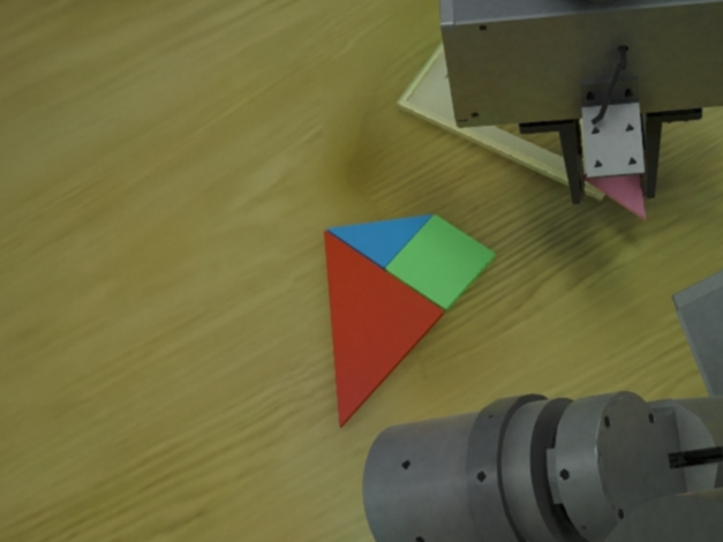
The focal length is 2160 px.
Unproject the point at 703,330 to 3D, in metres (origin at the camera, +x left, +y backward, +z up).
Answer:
(-0.137, -0.864, -0.024)

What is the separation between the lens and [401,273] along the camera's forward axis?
1.14 m

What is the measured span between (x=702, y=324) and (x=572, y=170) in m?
0.24

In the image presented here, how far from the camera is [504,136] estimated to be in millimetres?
1180

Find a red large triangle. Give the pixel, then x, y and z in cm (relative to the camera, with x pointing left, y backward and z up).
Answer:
(366, 298), at (-0.2, -113.8, -1.4)

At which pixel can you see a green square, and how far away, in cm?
[442,245], 114.9 cm

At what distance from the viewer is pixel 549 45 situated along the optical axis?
3.231ft

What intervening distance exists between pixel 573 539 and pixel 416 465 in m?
0.06

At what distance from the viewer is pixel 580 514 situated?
0.72 metres

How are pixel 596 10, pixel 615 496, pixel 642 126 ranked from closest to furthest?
pixel 615 496 → pixel 596 10 → pixel 642 126

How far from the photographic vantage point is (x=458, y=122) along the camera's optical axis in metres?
1.04

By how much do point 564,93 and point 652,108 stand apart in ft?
0.15

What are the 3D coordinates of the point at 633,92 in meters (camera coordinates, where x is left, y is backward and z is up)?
(-0.128, -1.015, 0.084)

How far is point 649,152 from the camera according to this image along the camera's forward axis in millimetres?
1078

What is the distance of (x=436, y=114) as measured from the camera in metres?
1.19

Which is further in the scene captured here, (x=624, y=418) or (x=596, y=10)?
(x=596, y=10)

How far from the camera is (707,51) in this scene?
99.1 centimetres

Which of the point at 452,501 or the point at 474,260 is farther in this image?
the point at 474,260

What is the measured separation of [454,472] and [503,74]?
0.31 metres

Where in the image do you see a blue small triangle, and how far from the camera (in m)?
(382,238), 1.156 m
